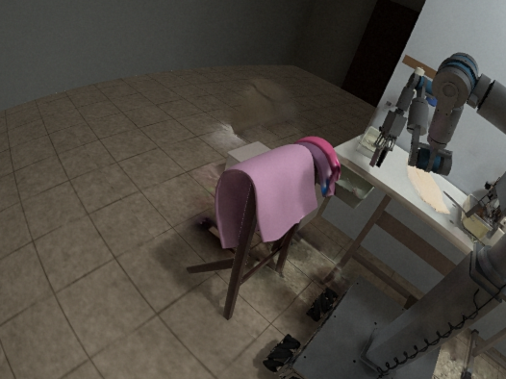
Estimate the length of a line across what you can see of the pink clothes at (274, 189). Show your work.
True size ≈ 23.5 cm
Opposite edges: (261, 153), (289, 227)
Size in pixels = sqrt((289 - 261)^2 + (227 - 153)^2) = 79 px
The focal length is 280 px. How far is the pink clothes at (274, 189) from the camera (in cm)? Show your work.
Depth = focal length * true size / size in pixels = 280 * 23.5 / 79 = 83.3 cm
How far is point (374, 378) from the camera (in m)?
0.881
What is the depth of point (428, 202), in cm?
107.0
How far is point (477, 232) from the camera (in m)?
0.960
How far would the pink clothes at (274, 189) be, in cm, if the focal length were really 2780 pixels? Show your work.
Depth = focal length * true size / size in pixels = 2780 * 23.5 / 79 = 827.0 cm
